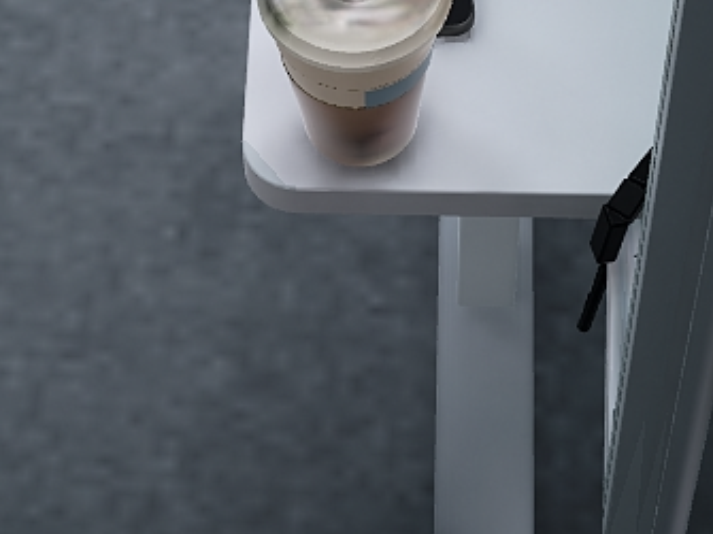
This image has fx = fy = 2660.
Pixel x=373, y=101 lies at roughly one hundred thirty-two centimetres from the camera.
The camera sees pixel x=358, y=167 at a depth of one hundred forty centimetres.
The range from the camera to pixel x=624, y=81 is one hundred forty-two centimetres.
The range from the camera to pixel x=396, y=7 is one hundred thirty centimetres.
